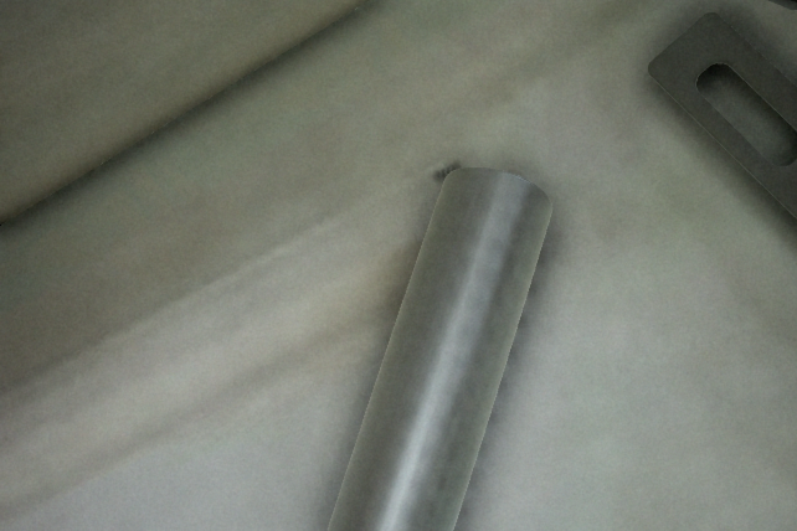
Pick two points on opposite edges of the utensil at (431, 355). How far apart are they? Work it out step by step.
Physical span: about 2.1 cm
Endpoints: (388, 341), (501, 378)
Span in the image = sqrt((501 - 388)^2 + (378 - 341)^2) = 119 px
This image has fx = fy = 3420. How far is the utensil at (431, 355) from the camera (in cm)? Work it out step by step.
Depth = focal length * physical span / span in the image = 3420 * 2.1 / 119 = 60.4 cm
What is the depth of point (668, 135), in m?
0.649
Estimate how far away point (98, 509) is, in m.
0.625
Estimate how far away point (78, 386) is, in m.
0.634
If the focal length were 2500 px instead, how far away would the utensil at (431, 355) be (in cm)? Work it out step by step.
Depth = focal length * physical span / span in the image = 2500 * 2.1 / 119 = 44.1 cm
